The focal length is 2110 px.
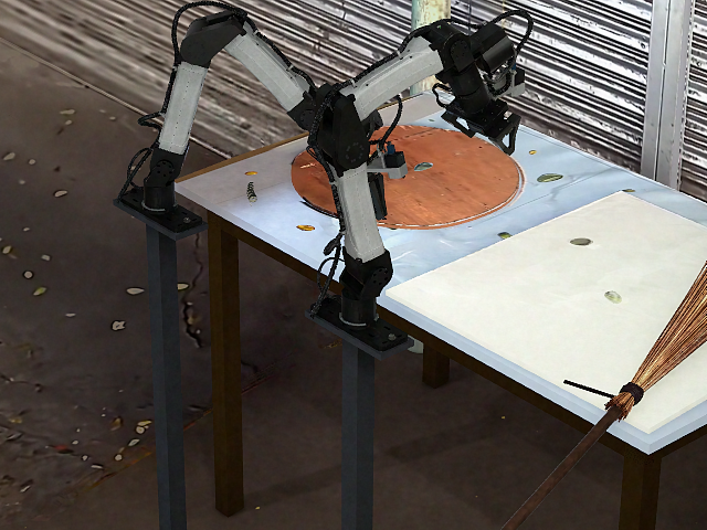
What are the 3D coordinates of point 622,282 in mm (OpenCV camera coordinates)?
(507, 32, 3966)

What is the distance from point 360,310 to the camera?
3.75 metres

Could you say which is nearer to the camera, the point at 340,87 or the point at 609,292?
the point at 340,87

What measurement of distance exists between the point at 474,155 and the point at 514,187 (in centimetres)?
17.1

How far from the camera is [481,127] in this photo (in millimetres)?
3701

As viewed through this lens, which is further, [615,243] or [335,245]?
[615,243]

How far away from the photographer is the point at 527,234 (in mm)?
4136

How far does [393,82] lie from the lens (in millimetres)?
3581

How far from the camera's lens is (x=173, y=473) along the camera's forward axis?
4472mm

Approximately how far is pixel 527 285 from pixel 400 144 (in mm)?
676

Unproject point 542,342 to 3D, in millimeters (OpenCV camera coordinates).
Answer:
(339, 139, 3764)

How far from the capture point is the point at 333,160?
3.60 meters

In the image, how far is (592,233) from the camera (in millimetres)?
4142

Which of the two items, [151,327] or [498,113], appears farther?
[151,327]

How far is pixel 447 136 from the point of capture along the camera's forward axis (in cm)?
455.2

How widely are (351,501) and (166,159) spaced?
760 mm

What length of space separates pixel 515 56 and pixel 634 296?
54.6cm
